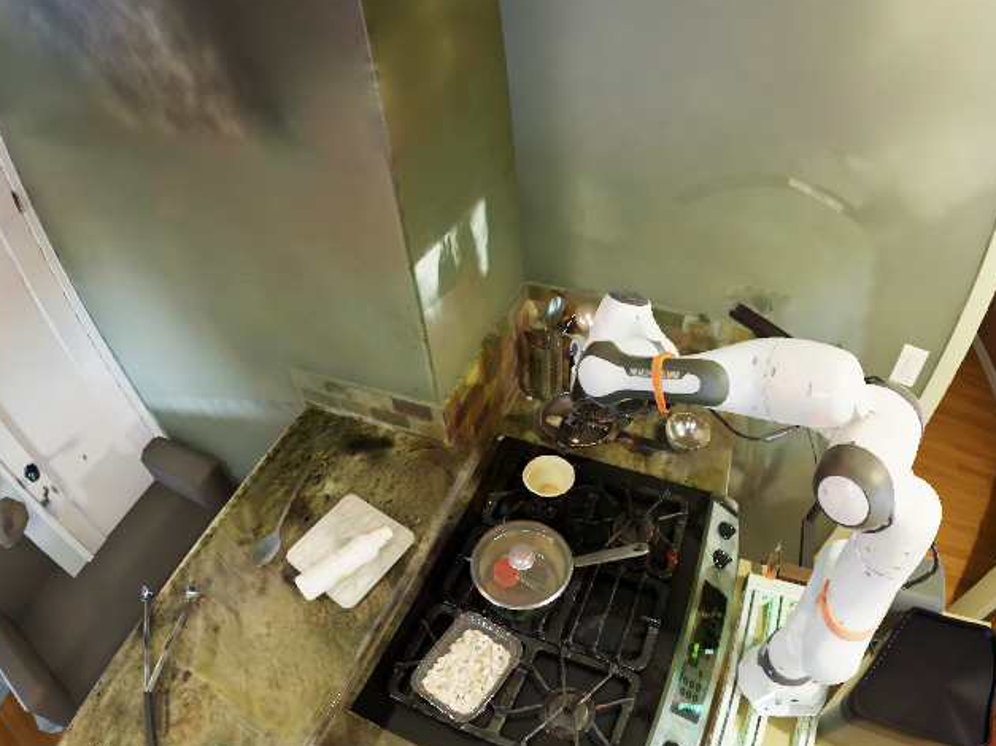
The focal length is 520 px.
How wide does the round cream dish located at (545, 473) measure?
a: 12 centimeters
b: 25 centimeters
a
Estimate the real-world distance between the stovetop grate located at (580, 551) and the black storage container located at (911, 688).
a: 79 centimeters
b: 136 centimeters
a
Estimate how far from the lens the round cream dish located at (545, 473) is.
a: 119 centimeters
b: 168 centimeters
a
